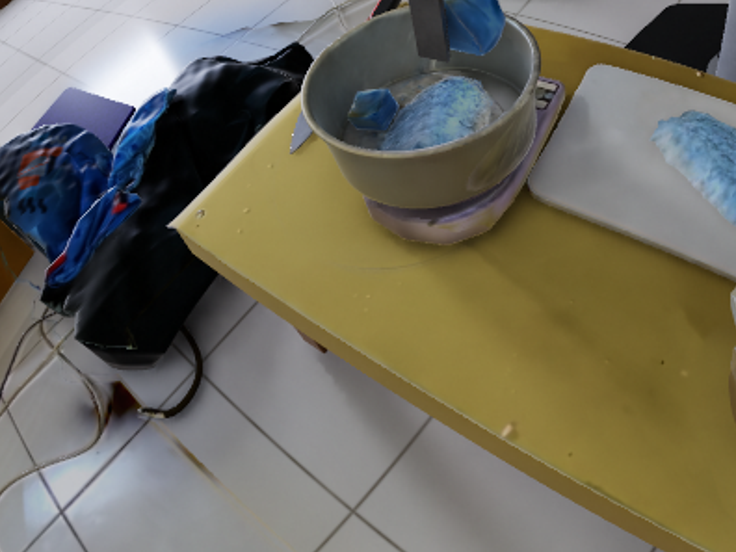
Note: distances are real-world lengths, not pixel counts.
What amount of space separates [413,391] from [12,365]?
77.0 centimetres

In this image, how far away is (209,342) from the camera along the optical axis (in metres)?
0.730

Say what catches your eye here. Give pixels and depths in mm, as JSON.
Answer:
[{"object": "metal pot", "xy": [352, 64], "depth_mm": 466}, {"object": "blue chunk", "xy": [385, 108], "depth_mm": 459}, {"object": "blue patterned cloth", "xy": [95, 186], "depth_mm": 784}, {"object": "white cutting board", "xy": [593, 171], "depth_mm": 426}]

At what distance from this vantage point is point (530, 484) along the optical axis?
0.538m

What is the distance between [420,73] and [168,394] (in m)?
0.537

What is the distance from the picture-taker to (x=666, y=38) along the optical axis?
786 mm

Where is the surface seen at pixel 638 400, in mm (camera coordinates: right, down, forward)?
(187, 88, 330)

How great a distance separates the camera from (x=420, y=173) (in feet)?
1.211

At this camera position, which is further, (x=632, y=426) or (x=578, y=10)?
(x=578, y=10)

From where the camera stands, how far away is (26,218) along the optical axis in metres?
0.757

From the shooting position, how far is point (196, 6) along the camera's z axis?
4.467 feet

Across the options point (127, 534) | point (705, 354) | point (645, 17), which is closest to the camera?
point (705, 354)

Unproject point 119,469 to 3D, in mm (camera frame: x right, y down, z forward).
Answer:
(-334, 277, 648)

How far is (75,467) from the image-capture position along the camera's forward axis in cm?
66.1

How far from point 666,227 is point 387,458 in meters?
0.388

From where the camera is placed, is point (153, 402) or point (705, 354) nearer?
point (705, 354)

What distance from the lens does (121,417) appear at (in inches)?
27.28

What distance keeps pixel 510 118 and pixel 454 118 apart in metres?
0.099
